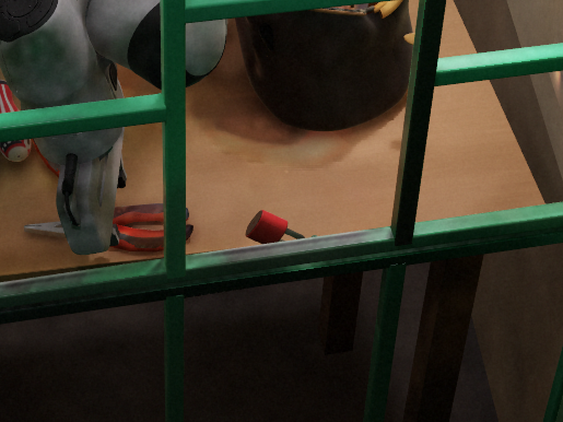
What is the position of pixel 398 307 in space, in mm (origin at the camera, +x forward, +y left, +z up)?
(1865, -120, -99)

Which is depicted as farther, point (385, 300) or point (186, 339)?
point (186, 339)

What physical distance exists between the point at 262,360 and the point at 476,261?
75.4 centimetres

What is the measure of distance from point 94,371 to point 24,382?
0.346 ft

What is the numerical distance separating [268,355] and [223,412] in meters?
0.128

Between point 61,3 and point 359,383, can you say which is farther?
point 359,383

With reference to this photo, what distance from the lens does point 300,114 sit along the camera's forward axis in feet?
6.503

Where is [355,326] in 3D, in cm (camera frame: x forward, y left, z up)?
(274.8, -11.2, -17.4)

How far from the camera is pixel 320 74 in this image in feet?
6.389

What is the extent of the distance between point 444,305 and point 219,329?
74.0 centimetres

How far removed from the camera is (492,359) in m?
2.726

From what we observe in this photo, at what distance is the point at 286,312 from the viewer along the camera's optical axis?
2837 millimetres

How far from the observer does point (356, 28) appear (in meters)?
1.907

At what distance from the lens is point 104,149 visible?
1.763 metres

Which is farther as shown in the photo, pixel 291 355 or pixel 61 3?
pixel 291 355

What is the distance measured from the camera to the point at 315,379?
9.027 ft

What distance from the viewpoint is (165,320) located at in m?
1.811
